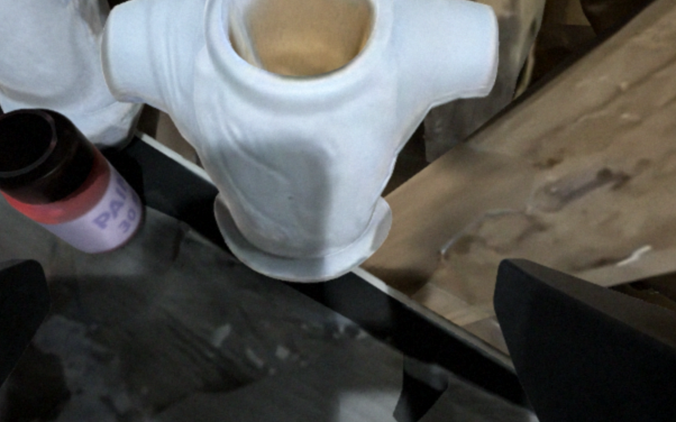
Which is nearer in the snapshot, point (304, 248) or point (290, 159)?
point (290, 159)

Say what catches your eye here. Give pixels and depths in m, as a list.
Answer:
- white puppet torso [332, 128]: 0.105 m
- red paint jar [102, 218]: 0.167 m

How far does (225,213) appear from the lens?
0.168 m

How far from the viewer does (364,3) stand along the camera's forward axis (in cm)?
11.4

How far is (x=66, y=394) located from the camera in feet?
0.535

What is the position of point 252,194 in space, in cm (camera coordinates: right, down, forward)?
(-2.6, -0.5, 12.9)

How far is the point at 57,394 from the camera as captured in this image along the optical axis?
0.163 meters

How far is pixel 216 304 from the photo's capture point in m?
0.179

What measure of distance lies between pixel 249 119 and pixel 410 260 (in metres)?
0.230

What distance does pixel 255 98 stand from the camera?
0.100 meters

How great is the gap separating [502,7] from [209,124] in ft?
0.815

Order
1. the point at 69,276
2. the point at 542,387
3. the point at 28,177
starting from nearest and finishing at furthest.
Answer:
the point at 542,387 < the point at 28,177 < the point at 69,276

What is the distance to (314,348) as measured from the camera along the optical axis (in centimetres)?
17.1

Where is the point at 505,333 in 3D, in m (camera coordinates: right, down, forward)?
(0.030, 0.022, 0.075)

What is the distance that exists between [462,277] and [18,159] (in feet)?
0.816

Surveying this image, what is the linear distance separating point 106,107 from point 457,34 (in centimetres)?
15.3

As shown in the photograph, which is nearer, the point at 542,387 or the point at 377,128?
the point at 542,387

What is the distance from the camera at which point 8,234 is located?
0.633ft
